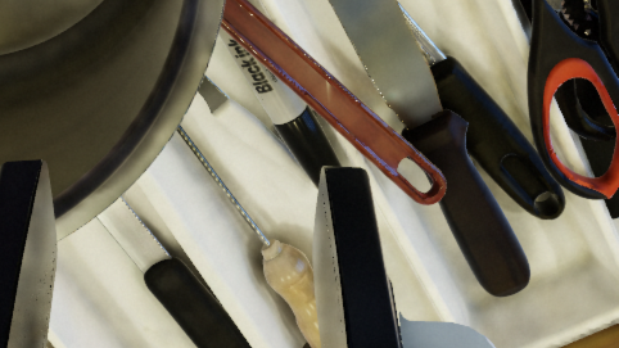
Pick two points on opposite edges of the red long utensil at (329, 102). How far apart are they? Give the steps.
Real size ≈ 1.8 cm
Edge pixels: (318, 115), (344, 86)
Apparent size = √((344 − 318)² + (115 − 86)²) = 39 px
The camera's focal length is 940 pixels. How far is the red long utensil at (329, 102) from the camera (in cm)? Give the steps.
Distance from the camera = focal length × real size / apparent size = 940 × 1.8 / 39 = 43.4 cm
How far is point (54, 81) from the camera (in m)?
0.298
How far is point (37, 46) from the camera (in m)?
0.304
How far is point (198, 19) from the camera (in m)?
0.194
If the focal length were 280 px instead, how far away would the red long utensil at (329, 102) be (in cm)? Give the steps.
Distance from the camera = focal length × real size / apparent size = 280 × 1.8 / 39 = 12.9 cm
